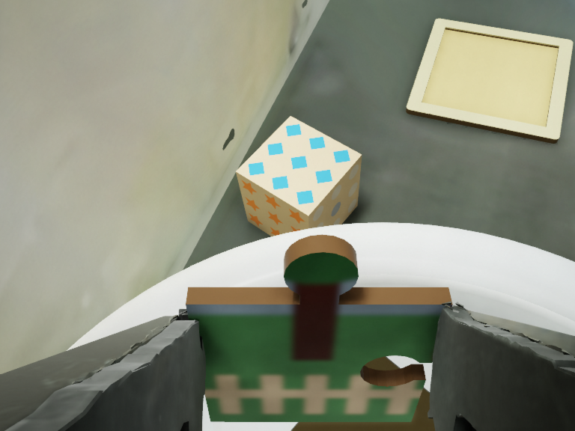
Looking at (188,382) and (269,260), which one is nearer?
(188,382)

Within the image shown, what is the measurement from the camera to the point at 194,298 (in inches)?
2.62

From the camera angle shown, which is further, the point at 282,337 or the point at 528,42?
the point at 528,42

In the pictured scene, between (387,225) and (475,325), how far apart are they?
82mm

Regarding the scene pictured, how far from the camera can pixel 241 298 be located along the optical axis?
0.218 feet

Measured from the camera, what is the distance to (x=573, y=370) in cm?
3.8

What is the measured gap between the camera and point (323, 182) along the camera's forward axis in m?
0.352

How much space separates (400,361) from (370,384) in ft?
0.185

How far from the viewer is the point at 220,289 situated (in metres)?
0.067

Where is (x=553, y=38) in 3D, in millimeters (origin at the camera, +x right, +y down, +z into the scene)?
(216, -144, 477)

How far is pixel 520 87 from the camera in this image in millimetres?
453

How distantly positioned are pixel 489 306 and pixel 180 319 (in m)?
0.085

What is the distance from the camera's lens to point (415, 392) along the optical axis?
81mm

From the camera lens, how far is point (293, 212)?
1.144 ft

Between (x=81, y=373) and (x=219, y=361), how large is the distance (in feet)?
0.118

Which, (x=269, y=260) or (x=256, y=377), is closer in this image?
(x=256, y=377)

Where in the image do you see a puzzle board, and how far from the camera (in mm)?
[496,72], 464 mm

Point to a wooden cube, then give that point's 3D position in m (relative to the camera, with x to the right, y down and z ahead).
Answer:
[274,187], at (-0.008, -0.017, 0.352)

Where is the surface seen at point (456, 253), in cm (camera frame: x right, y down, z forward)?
(3.8, 0.9, 13.2)
